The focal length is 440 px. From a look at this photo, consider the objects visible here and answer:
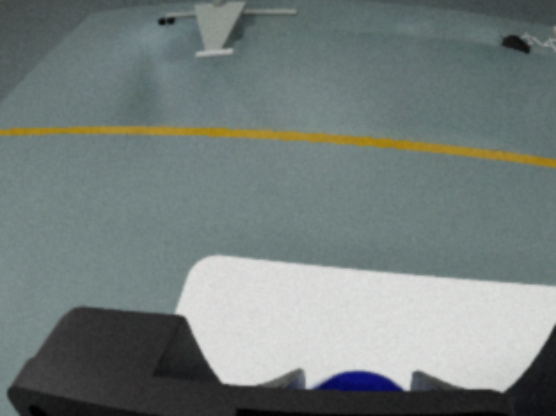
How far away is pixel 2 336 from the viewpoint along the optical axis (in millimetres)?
1334

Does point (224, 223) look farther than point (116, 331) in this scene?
Yes

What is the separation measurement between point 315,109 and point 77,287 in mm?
1205

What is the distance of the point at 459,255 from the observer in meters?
1.322

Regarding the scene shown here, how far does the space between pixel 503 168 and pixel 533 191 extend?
0.154m

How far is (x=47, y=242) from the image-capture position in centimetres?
158.7

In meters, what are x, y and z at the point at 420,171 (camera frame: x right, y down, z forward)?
(0.527, -0.139, 1.576)

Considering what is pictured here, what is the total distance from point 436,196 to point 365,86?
724mm

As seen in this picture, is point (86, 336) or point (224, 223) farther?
point (224, 223)

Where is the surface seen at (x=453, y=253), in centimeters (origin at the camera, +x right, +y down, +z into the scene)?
(56.4, 14.4, 133.0)

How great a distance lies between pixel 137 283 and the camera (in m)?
1.412

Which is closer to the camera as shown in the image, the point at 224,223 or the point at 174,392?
the point at 174,392

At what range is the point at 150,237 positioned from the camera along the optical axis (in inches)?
60.35

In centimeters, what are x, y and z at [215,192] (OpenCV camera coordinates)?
(-23.2, -5.7, 162.9)

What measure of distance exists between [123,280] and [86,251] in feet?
0.751

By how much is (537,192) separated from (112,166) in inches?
67.95

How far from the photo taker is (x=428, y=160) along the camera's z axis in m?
1.607

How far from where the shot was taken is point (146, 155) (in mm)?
1827

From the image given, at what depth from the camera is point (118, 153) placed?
186.6 cm

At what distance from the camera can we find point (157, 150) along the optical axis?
184.0 cm

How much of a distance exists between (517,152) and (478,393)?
183.4 cm
